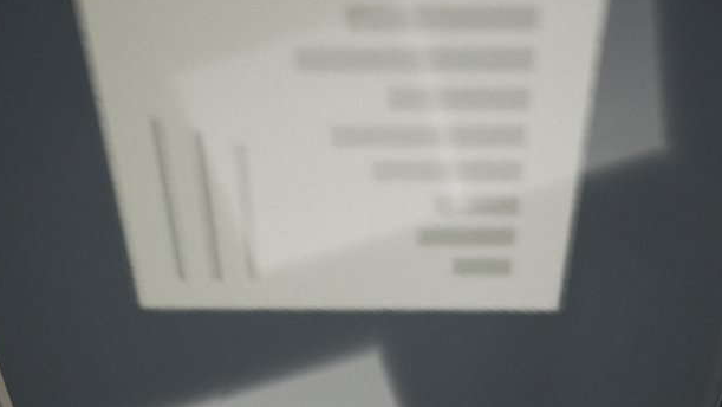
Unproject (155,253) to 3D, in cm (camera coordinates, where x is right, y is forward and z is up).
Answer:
(-1.8, 6.8, -0.4)

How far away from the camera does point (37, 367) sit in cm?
7.5

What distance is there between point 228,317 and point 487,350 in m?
0.025

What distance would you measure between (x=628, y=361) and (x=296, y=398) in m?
0.032

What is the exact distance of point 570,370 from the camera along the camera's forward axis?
74 mm

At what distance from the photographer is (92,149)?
6.3 centimetres

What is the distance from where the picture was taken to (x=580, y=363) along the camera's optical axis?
0.241ft

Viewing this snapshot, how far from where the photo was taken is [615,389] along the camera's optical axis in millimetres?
75

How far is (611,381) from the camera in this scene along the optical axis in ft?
0.245

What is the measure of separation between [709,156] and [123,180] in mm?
48

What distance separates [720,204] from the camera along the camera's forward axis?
64 mm

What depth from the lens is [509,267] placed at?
0.068 m

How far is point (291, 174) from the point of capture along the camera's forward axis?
0.064 meters

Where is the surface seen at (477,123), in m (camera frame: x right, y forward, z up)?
(0.009, 0.061, 0.006)

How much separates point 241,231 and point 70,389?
0.027 meters

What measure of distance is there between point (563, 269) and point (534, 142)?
1.3cm

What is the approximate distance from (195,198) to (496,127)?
0.084ft

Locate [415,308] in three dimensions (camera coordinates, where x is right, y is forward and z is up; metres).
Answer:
(0.005, 0.071, -0.010)
